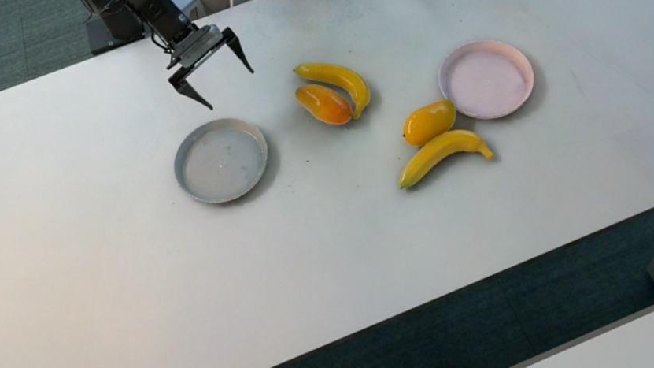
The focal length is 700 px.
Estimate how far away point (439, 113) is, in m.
1.288
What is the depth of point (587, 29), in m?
1.421
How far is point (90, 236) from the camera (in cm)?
129.9
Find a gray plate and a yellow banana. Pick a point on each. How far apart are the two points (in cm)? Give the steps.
Gray plate: pixel (202, 166), depth ≈ 135.1 cm
Yellow banana: pixel (414, 166), depth ≈ 125.9 cm
Offset in the image plane ≈ 40.2 cm
Depth offset = 135.1 - 125.9 = 9.2 cm
Straight-line distance = sqrt(offset in the image plane^2 + depth offset^2) = sqrt(40.2^2 + 9.2^2) = 41.2 cm
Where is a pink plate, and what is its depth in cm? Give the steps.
Location: (499, 78)
Edge pixels: (438, 79), (533, 79)
Apparent size = 533 - 438 = 95 px
Real size ≈ 18.3 cm
Distance from the camera = focal length * real size / apparent size = 700 * 18.3 / 95 = 134.8 cm
